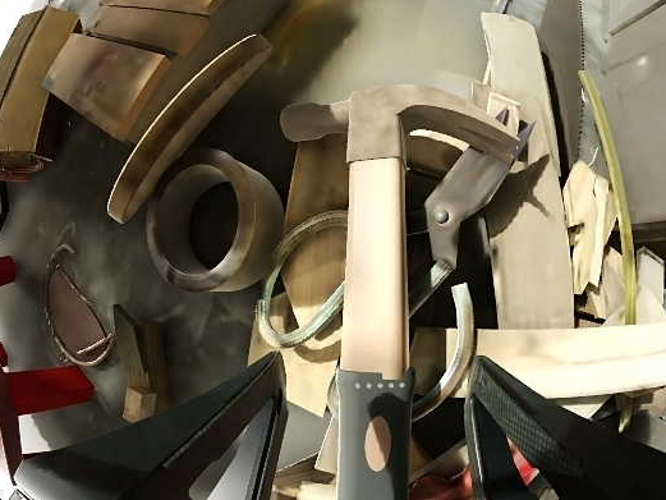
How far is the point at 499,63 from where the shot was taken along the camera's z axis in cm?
18.8

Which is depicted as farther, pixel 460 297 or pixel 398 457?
pixel 460 297

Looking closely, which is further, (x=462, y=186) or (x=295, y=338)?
(x=295, y=338)

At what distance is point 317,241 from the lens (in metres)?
0.201

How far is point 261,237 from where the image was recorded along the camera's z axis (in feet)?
0.659

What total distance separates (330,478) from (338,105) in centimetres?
27.5

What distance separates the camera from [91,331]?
0.267m

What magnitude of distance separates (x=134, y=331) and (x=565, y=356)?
0.304 m

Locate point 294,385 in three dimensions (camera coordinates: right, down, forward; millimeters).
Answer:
(-29, 97, 208)

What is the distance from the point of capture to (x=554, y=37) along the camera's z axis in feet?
0.673

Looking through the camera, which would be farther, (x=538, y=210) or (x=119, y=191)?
(x=538, y=210)

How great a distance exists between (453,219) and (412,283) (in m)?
0.047

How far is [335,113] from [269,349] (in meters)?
0.167

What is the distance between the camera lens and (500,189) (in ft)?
0.578

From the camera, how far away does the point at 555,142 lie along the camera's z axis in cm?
17.7

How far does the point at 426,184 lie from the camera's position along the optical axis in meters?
0.193

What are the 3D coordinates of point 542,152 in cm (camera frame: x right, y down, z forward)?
(14.5, -6.7, 17.3)
